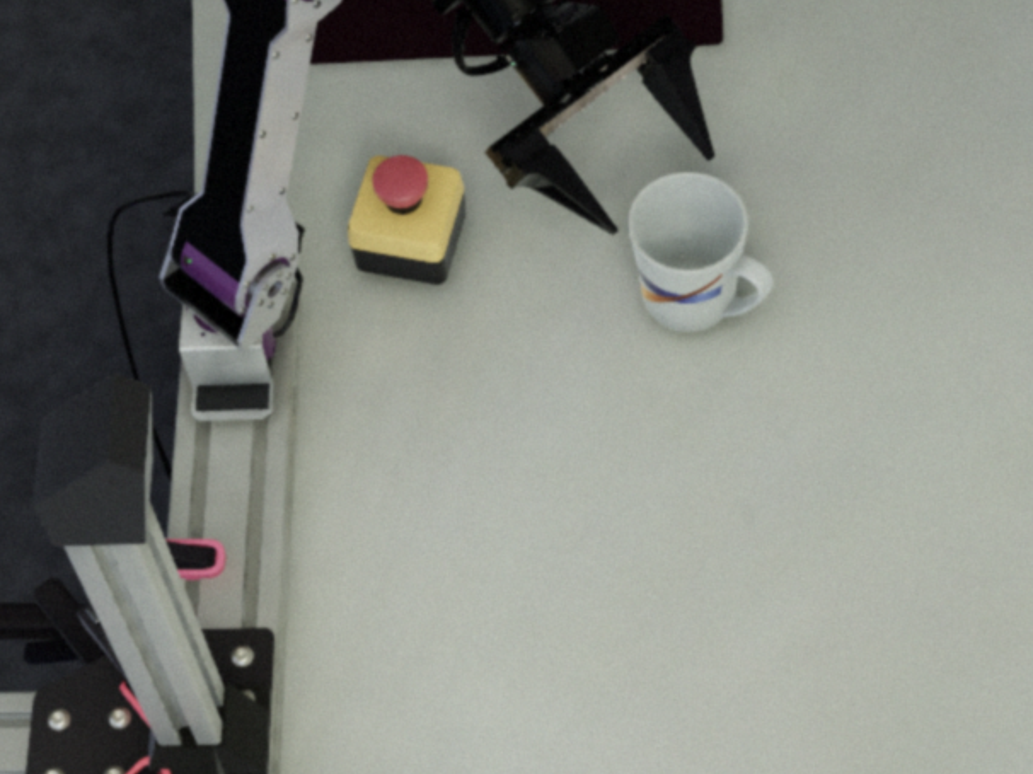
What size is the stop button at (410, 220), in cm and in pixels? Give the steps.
Physical span ≈ 8.4 cm
Opposite edges: (354, 205), (459, 233)
Span in pixels = √((459 - 354)² + (233 - 205)²) = 109 px
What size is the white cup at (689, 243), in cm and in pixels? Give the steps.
Physical span ≈ 11.7 cm
Opposite edges: (664, 175), (719, 320)
Span in pixels = √((719 - 664)² + (320 - 175)²) = 155 px
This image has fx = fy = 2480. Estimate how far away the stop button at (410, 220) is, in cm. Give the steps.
Distance from the camera = focal length · physical span / span in pixels = 2480 · 8.4 / 109 = 191.1 cm
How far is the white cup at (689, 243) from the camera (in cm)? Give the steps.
Distance from the camera = focal length · physical span / span in pixels = 2480 · 11.7 / 155 = 187.2 cm
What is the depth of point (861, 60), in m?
1.910
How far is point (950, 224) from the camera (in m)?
1.823
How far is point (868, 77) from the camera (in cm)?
190.1
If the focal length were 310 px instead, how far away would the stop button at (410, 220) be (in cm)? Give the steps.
Distance from the camera = focal length · physical span / span in pixels = 310 · 8.4 / 109 = 23.9 cm
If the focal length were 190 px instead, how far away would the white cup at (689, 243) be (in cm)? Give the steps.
Distance from the camera = focal length · physical span / span in pixels = 190 · 11.7 / 155 = 14.3 cm
